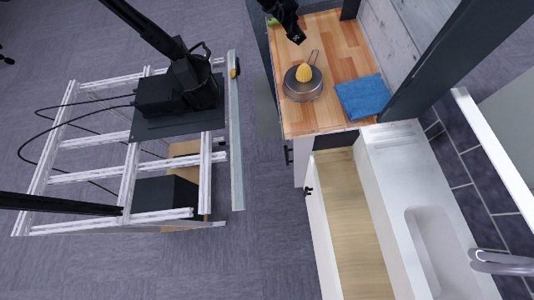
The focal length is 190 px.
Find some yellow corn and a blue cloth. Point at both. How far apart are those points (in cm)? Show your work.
Yellow corn: pixel (305, 70), depth ≈ 43.0 cm
Blue cloth: pixel (367, 102), depth ≈ 43.9 cm
Offset across the image ≈ 15.7 cm
Depth offset = 43.9 - 43.0 = 0.9 cm
Total distance = √(offset across the image² + depth offset²) = √(15.7² + 0.9²) = 15.7 cm
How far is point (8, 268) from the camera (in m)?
1.033
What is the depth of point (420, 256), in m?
0.405
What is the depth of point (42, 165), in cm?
51.0
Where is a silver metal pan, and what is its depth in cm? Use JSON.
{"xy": [315, 86], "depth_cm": 44.8}
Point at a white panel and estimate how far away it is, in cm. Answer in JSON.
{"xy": [328, 249], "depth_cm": 44.9}
